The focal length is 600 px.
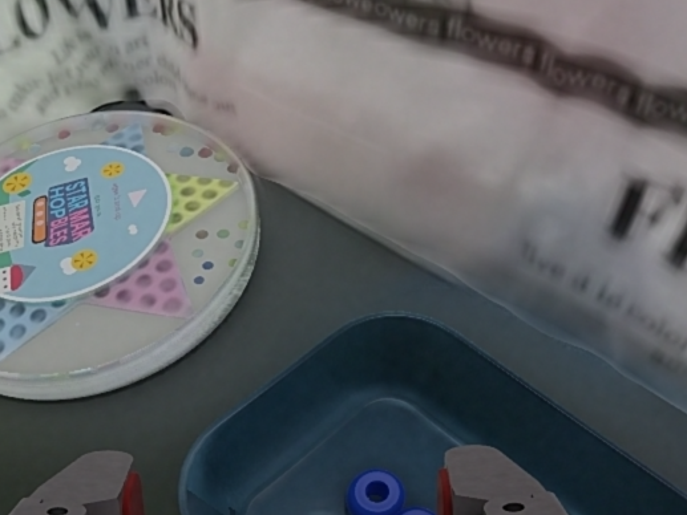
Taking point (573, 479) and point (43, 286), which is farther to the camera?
point (43, 286)

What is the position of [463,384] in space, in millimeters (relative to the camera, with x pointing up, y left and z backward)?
(-66, -62, -303)

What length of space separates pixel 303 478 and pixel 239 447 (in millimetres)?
43

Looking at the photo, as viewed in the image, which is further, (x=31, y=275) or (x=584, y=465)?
(x=31, y=275)

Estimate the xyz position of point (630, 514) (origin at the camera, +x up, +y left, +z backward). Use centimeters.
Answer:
(-12.9, -14.0, -25.3)

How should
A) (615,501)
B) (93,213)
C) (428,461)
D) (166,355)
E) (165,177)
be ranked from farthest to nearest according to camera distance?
(165,177)
(93,213)
(166,355)
(428,461)
(615,501)

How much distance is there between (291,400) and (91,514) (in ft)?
0.474

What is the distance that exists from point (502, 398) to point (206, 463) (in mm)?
145

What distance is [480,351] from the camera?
291mm

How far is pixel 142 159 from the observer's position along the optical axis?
434 millimetres

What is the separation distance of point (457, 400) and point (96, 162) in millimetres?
316

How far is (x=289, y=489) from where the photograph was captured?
0.292 metres

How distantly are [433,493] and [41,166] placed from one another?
36.8cm

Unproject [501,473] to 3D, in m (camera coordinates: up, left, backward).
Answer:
(-0.068, -0.049, -0.175)

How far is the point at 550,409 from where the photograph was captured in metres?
0.270

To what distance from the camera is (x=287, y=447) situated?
0.299m

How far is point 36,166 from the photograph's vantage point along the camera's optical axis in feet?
1.397

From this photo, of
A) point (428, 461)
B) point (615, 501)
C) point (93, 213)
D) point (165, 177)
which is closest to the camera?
point (615, 501)

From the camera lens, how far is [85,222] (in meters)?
0.385

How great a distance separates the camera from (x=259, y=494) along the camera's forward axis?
28.9 cm

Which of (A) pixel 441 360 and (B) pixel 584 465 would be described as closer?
(B) pixel 584 465

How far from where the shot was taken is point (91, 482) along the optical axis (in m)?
0.166

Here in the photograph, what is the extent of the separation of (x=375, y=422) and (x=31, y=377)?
194 mm
